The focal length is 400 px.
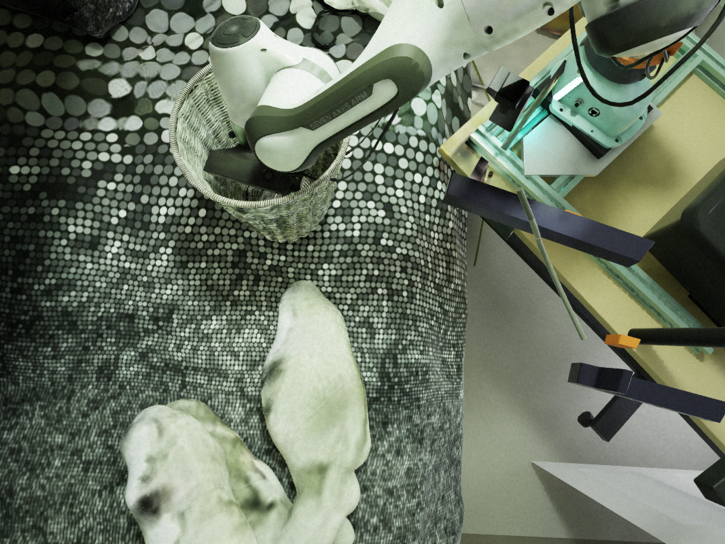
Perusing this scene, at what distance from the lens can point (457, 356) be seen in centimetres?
101.6

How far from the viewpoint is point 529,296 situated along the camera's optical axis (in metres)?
1.690

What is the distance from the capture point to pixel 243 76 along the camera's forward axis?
1.715 feet

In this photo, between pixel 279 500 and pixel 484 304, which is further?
pixel 484 304

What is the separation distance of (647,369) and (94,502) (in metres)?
1.142

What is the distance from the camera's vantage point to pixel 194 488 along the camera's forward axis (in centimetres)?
62.1

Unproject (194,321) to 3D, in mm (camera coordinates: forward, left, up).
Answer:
(810, 347, -102)

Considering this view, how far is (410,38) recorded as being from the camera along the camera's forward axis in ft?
1.288

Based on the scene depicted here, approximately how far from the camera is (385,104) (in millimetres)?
436

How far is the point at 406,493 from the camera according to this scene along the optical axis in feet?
2.698

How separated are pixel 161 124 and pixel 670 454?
6.984ft

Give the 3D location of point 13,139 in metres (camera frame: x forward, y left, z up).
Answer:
(0.820, 0.740, 0.282)

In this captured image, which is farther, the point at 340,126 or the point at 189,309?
the point at 189,309

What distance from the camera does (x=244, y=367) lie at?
81.5 centimetres

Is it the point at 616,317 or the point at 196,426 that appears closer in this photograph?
the point at 196,426

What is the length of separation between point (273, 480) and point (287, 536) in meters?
0.099

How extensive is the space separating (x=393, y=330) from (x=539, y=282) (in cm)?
109.0
